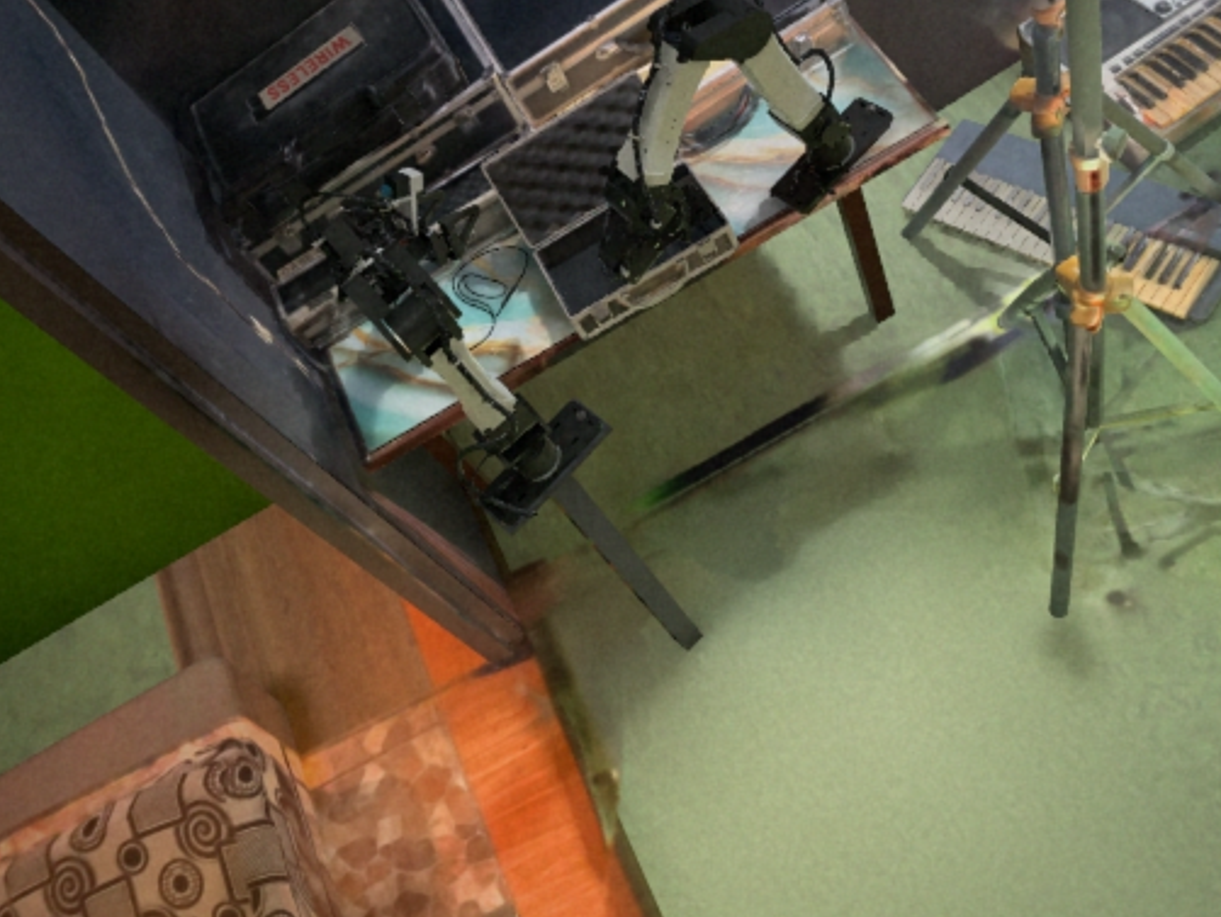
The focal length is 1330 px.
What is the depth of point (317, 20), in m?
2.07
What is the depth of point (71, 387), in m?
2.56
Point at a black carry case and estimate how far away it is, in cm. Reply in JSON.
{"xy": [351, 98], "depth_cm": 197.8}
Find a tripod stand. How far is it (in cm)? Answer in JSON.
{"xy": [1047, 117], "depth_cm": 203.3}
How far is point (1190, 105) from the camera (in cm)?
249.2
